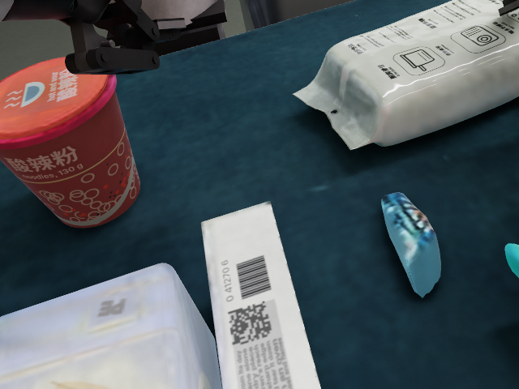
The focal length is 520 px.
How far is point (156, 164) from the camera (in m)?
0.520
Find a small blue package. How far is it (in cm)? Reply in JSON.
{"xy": [404, 215], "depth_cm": 38.4}
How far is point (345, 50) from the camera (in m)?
0.485
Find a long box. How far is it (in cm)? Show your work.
Position in the image: (252, 269)
Edge pixels: (213, 316), (295, 294)
Size in the image = √((295 − 213)² + (316 − 294)²) = 85 px
True size ≈ 4.7 cm
Depth = focal length × true size / size in the image = 520 × 4.7 / 85 = 28.8 cm
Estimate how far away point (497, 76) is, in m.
0.447
